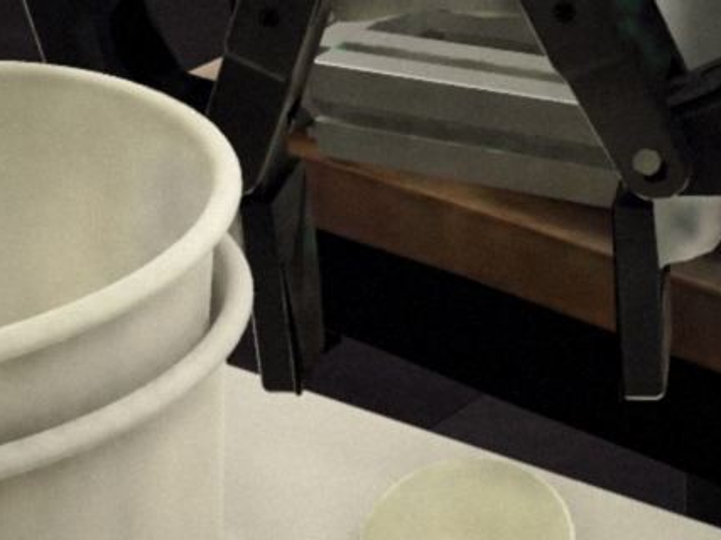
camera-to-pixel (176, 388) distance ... 27.7 centimeters.
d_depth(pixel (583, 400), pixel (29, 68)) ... 58.2 centimeters.
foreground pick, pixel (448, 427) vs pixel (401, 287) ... Pixel (401, 287).
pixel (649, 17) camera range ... 41.8 centimeters.
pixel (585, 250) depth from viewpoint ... 87.8 centimeters.
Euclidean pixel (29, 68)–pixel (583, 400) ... 59.9 centimeters.
